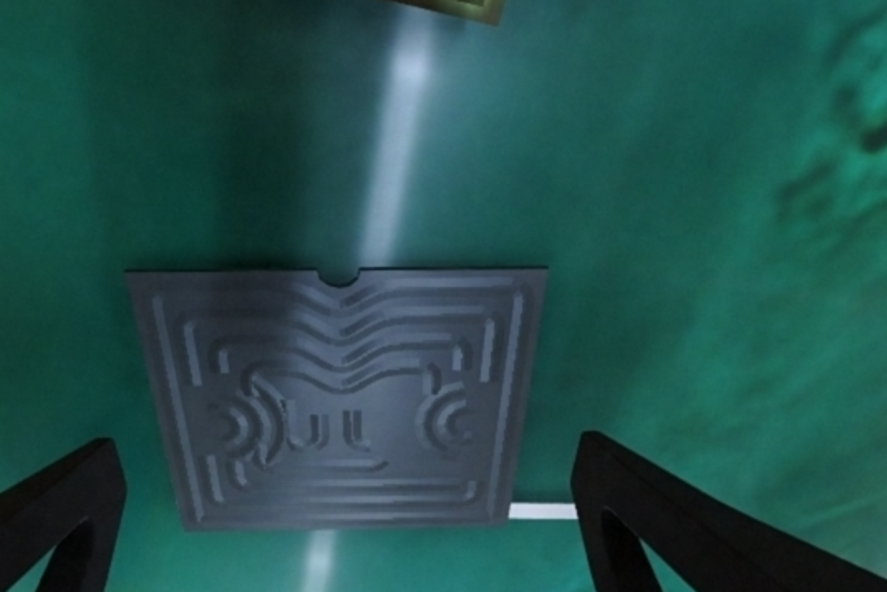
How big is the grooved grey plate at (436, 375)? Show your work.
Actual span ≈ 8.0 cm
Opposite edges: (152, 400), (528, 397)
Span in the image = √((528 - 152)² + (400 - 397)²) = 376 px
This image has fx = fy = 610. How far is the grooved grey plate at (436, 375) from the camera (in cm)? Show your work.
Depth = focal length · actual span / span in the image = 610 · 8.0 / 376 = 13.0 cm
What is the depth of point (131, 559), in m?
0.159
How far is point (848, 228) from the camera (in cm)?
11.5
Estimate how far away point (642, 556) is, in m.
0.104
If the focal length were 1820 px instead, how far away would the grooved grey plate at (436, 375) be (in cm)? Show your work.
Depth = focal length · actual span / span in the image = 1820 · 8.0 / 376 = 38.7 cm
